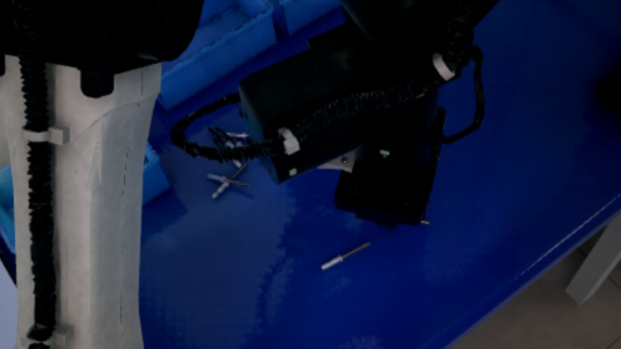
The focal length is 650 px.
Prompt: Which lies at the greater depth: the point at column 347, row 204 or the point at column 456, row 25?
Response: The point at column 347, row 204

Prompt: Which of the point at column 115, row 124 and the point at column 258, row 161 is at the front, depth-wise?
Response: The point at column 115, row 124

Prompt: How far from the camera would you say the point at column 157, row 120 is in metres?
Response: 0.662 m

Prompt: Does the camera see the point at column 215, row 30 at a greater distance than the point at column 129, row 235? Answer yes or no.
Response: Yes

Prompt: How far is the point at column 157, row 120 away from the point at column 456, row 25 in metres?
Response: 0.416 m

Prompt: Straight-line distance, the point at column 215, row 30 to the point at column 115, row 124 in metres?
Response: 0.446 m

Prompt: Measure how far the point at column 347, row 204 and the point at column 258, row 161 are from each other. Use metres.
Response: 0.174 m

